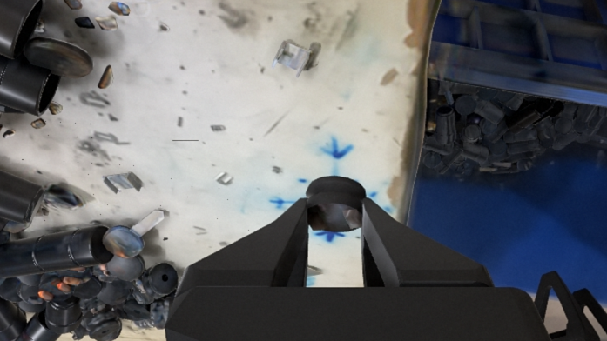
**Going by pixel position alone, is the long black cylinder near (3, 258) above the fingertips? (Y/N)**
N

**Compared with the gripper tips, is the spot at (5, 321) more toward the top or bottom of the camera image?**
Bottom

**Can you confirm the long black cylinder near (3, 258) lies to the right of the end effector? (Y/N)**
N

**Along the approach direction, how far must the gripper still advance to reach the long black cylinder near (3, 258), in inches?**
Approx. 3.8 in

